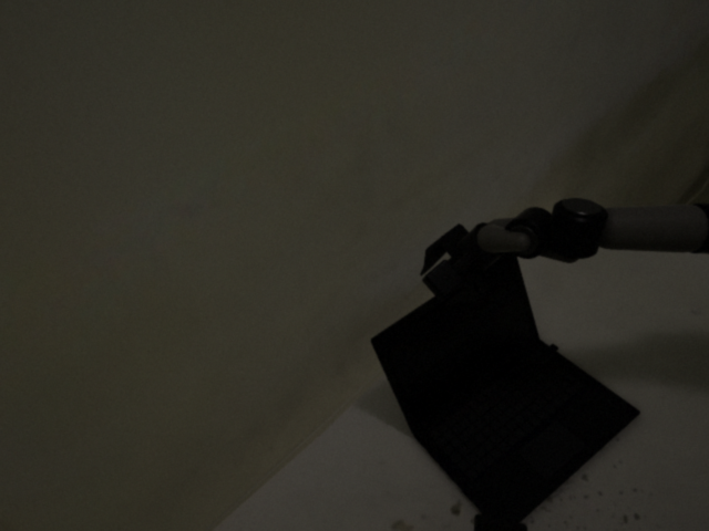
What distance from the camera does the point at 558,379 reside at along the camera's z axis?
2.927 ft

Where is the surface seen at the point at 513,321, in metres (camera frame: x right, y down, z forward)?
(0.291, 0.103, 0.920)

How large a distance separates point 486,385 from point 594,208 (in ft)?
1.373

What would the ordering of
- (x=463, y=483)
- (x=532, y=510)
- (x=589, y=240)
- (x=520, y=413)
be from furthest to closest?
1. (x=520, y=413)
2. (x=463, y=483)
3. (x=532, y=510)
4. (x=589, y=240)

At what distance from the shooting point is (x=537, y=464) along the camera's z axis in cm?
79.2

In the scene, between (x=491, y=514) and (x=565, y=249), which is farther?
(x=491, y=514)

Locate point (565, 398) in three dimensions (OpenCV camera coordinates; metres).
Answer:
(0.363, 0.230, 0.863)

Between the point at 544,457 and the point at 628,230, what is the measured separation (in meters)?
0.396

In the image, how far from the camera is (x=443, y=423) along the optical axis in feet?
2.874

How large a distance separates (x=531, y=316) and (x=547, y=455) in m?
0.250

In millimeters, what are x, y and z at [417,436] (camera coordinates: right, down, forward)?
(108, 296, 868)

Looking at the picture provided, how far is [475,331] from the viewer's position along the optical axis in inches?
34.75

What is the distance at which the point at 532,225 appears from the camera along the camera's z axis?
0.648 m

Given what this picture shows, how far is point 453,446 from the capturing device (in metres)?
0.841

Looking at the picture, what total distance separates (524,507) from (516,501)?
0.013 meters

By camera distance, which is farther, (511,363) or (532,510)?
(511,363)

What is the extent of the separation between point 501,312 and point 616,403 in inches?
9.29

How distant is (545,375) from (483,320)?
0.156 m

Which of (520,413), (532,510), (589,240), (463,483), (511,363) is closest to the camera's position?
(589,240)

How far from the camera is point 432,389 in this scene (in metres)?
0.867

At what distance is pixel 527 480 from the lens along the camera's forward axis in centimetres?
77.7

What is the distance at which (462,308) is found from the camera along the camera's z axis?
2.812 ft
